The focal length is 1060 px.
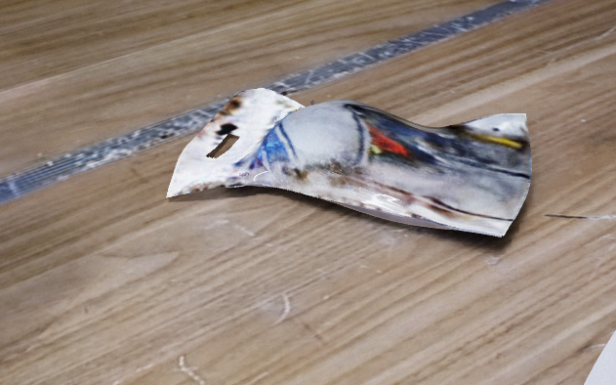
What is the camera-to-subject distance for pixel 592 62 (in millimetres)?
689

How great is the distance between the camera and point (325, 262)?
0.517 metres

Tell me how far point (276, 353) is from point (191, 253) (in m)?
0.082

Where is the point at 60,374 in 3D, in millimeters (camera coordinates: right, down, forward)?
(-106, 78, 453)

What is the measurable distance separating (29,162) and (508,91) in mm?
291

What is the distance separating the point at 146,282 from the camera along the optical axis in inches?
19.82

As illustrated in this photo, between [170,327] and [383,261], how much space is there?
11.0cm

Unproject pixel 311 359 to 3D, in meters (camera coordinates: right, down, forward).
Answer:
(0.002, 0.073, 0.463)

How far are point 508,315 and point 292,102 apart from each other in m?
0.208

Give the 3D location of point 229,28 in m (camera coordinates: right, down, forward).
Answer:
(-0.053, -0.111, 0.722)

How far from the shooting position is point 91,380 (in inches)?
17.75

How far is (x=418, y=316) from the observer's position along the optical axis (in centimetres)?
48.6

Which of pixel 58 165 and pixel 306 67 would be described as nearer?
pixel 58 165

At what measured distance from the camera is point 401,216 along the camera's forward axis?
0.531 m

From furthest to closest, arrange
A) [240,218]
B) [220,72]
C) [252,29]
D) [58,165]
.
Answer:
[252,29] → [220,72] → [58,165] → [240,218]

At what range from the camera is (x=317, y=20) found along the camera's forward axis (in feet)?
2.409

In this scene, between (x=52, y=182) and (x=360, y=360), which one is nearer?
(x=360, y=360)

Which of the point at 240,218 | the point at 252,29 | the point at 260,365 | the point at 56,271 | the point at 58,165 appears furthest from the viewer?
the point at 252,29

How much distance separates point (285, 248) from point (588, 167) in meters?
0.183

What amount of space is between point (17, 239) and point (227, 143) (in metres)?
0.135

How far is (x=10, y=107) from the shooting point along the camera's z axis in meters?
0.633

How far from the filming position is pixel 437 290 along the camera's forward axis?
1.643ft

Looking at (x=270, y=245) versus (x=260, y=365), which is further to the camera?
(x=270, y=245)
